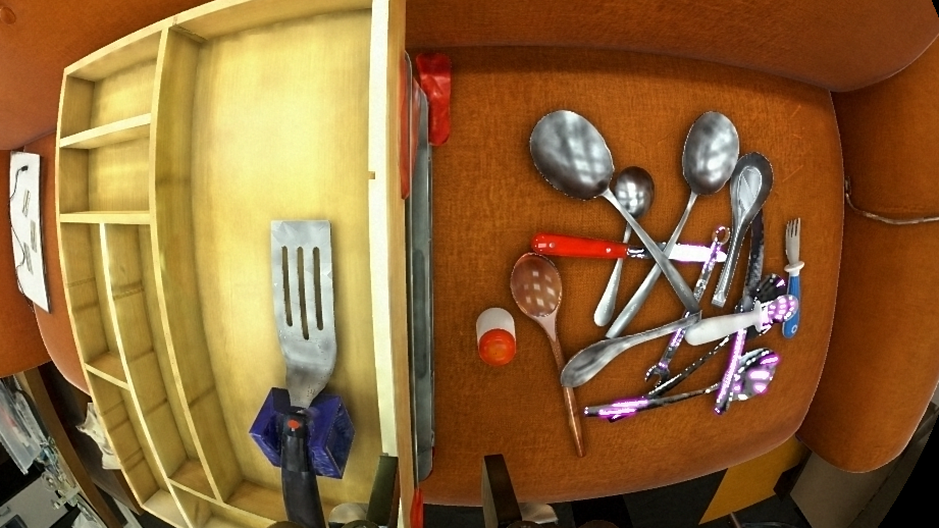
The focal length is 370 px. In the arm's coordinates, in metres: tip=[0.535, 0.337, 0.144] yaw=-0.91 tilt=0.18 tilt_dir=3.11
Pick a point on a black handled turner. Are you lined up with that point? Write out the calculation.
Black handled turner: pixel (301, 426)
Where the gripper would land: (466, 298)
Gap right in the picture ~ -0.085 m
Gap up in the picture ~ -0.028 m
Picture right, in the arm's axes = (cos(yaw), sin(yaw)) = (cos(-0.91), sin(-0.91)) = (0.614, -0.790)
Picture up, in the arm's axes = (-sin(yaw), cos(yaw)) = (0.790, 0.614)
Move = gap right * picture right + gap up * picture up = -0.085 * (0.614, -0.790) + (-0.028) * (0.790, 0.614) = (-0.074, 0.050) m
Goal = tip + move = (0.535, 0.337) + (-0.074, 0.050) = (0.461, 0.387) m
Distance to move = sqrt((-0.074)**2 + 0.050**2) = 0.089 m
Lined up (within 0.02 m)? 0.089 >= 0.02, so no
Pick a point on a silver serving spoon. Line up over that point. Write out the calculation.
Silver serving spoon: pixel (590, 169)
Where the gripper would land: (466, 298)
Gap right in the picture ~ 0.104 m
Gap up in the picture ~ 0.114 m
Picture right, in the arm's axes = (cos(yaw), sin(yaw)) = (cos(-0.91), sin(-0.91)) = (0.614, -0.790)
Picture up, in the arm's axes = (-sin(yaw), cos(yaw)) = (0.790, 0.614)
Move = gap right * picture right + gap up * picture up = 0.104 * (0.614, -0.790) + 0.114 * (0.790, 0.614) = (0.154, -0.012) m
Goal = tip + move = (0.535, 0.337) + (0.154, -0.012) = (0.689, 0.325) m
Distance to move = sqrt(0.154**2 + (-0.012)**2) = 0.154 m
Lined up before moving (within 0.02 m)? 0.154 >= 0.02, so no
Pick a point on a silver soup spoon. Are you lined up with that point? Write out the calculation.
Silver soup spoon: pixel (573, 373)
Where the gripper would land: (466, 298)
Gap right in the picture ~ 0.101 m
Gap up in the picture ~ -0.070 m
Picture right, in the arm's axes = (cos(yaw), sin(yaw)) = (cos(-0.91), sin(-0.91)) = (0.614, -0.790)
Picture up, in the arm's axes = (-sin(yaw), cos(yaw)) = (0.790, 0.614)
Move = gap right * picture right + gap up * picture up = 0.101 * (0.614, -0.790) + (-0.070) * (0.790, 0.614) = (0.007, -0.123) m
Goal = tip + move = (0.535, 0.337) + (0.007, -0.123) = (0.542, 0.214) m
Distance to move = sqrt(0.007**2 + (-0.123)**2) = 0.123 m
Lined up (within 0.02 m)? 0.123 >= 0.02, so no
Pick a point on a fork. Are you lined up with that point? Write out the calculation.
Fork: pixel (792, 246)
Where the gripper would land: (466, 298)
Gap right in the picture ~ 0.358 m
Gap up in the picture ~ 0.048 m
Picture right, in the arm's axes = (cos(yaw), sin(yaw)) = (cos(-0.91), sin(-0.91)) = (0.614, -0.790)
Picture up, in the arm's axes = (-sin(yaw), cos(yaw)) = (0.790, 0.614)
Move = gap right * picture right + gap up * picture up = 0.358 * (0.614, -0.790) + 0.048 * (0.790, 0.614) = (0.258, -0.253) m
Goal = tip + move = (0.535, 0.337) + (0.258, -0.253) = (0.793, 0.084) m
Distance to move = sqrt(0.258**2 + (-0.253)**2) = 0.361 m
Lined up (within 0.02 m)? 0.361 >= 0.02, so no
